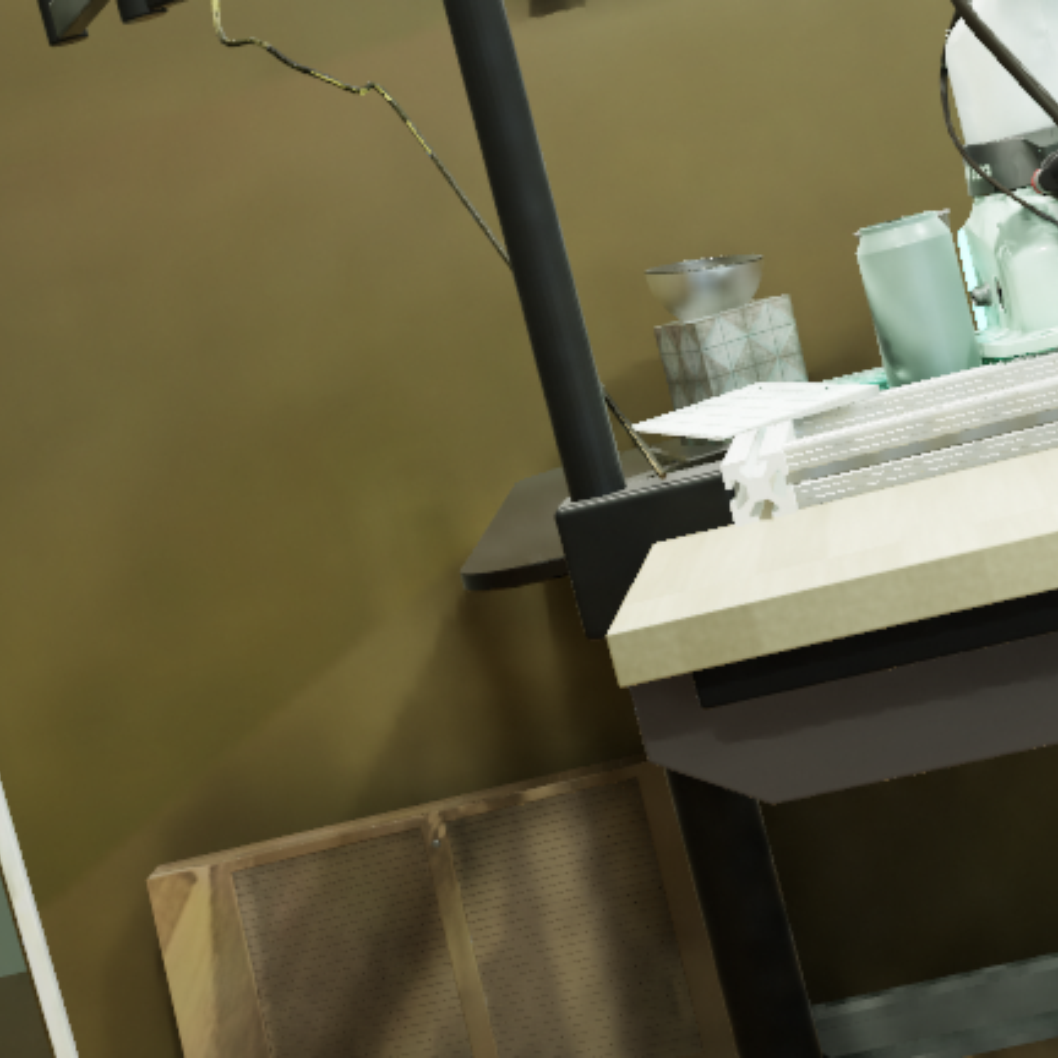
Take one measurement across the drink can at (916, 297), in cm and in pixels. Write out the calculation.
Real size: about 6.6 cm
Edges: (869, 309), (964, 286)
Apparent size = sqrt((964 - 869)^2 + (309 - 286)^2) = 98 px
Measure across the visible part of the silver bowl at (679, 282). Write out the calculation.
Real size: about 11.0 cm
Edges: (654, 296), (761, 278)
Apparent size = sqrt((761 - 654)^2 + (296 - 278)^2) = 109 px
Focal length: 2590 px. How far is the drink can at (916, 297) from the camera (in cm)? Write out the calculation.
Depth = focal length * real size / apparent size = 2590 * 6.6 / 98 = 174.4 cm
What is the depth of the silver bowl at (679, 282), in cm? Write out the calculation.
Depth = focal length * real size / apparent size = 2590 * 11.0 / 109 = 261.4 cm
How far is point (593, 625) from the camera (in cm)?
158.7
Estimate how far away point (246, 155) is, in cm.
284.4
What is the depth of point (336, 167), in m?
2.834
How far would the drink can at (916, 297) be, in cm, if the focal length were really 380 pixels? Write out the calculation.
Depth = focal length * real size / apparent size = 380 * 6.6 / 98 = 25.6 cm
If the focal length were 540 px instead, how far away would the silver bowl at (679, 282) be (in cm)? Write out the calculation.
Depth = focal length * real size / apparent size = 540 * 11.0 / 109 = 54.5 cm
